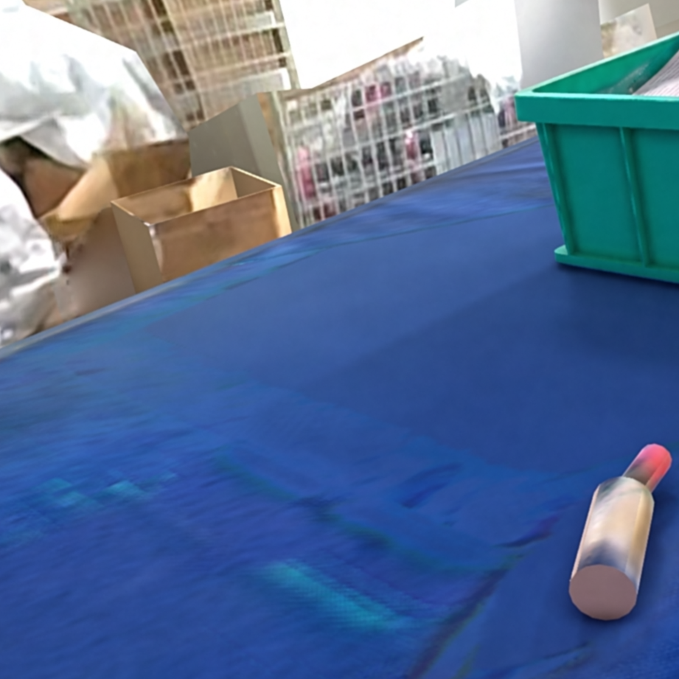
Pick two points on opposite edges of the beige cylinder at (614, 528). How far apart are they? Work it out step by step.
Physical span ≈ 3.2 cm
Edges: (586, 521), (647, 537)
Span in pixels = sqrt((647 - 586)^2 + (537 - 521)^2) = 63 px
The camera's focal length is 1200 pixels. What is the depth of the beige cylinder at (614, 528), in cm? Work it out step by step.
Distance = focal length * physical span / span in pixels = 1200 * 3.2 / 63 = 61.0 cm
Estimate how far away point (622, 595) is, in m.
0.566
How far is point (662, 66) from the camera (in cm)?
107.4
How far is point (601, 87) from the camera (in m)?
1.033
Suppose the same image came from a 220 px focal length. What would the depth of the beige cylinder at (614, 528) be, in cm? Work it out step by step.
Distance = focal length * physical span / span in pixels = 220 * 3.2 / 63 = 11.2 cm
